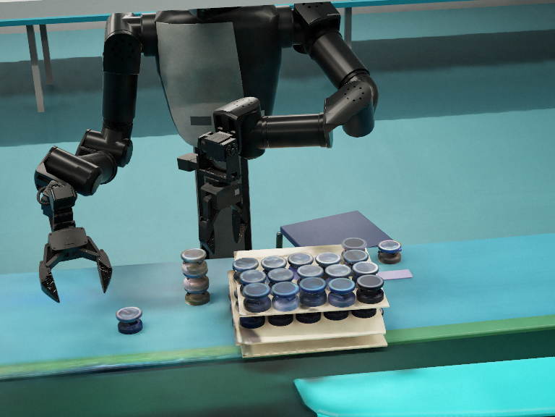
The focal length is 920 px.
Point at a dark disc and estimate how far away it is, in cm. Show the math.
Pixel: (195, 297)
Opposite edges: (185, 297), (210, 295)
Size in the image = √((210 - 185)² + (297 - 295)²) = 25 px
Actual size ≈ 6.1 cm
Distance = focal length × actual size / size in the image = 920 × 6.1 / 25 = 224.5 cm
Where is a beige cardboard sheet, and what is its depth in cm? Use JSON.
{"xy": [261, 336], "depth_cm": 203.8}
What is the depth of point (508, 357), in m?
2.027
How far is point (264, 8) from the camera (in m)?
2.176
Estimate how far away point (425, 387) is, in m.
1.904
